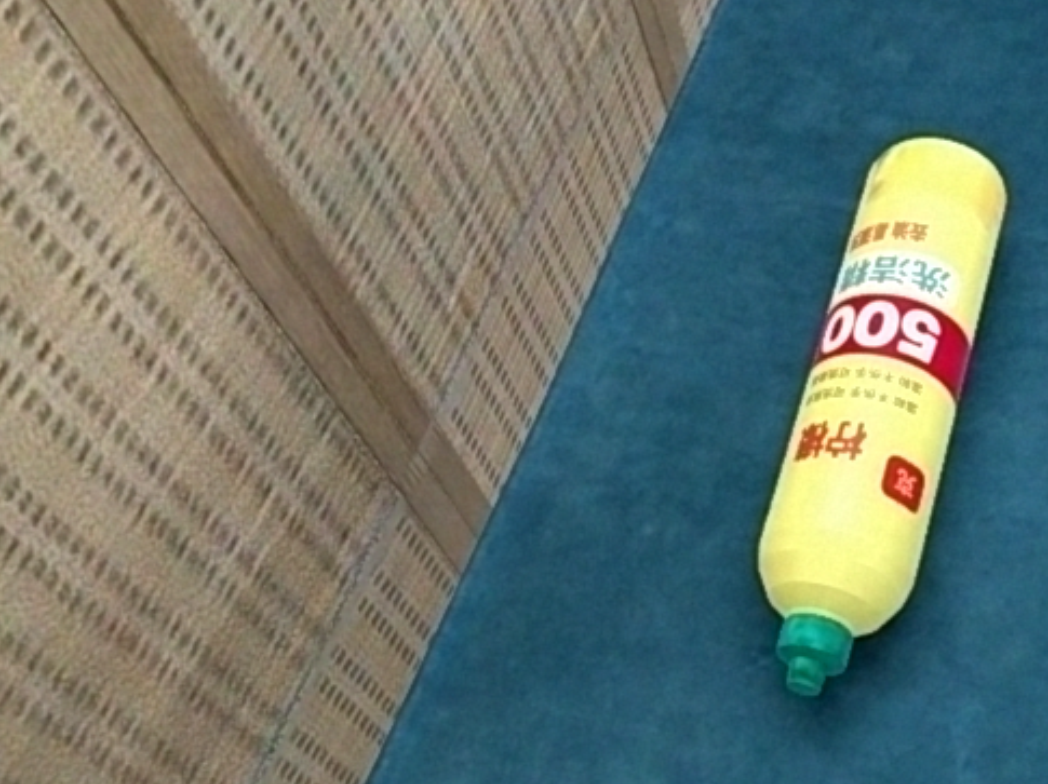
object width the yellow squeeze bottle at column 902, row 409: 5.8 centimetres
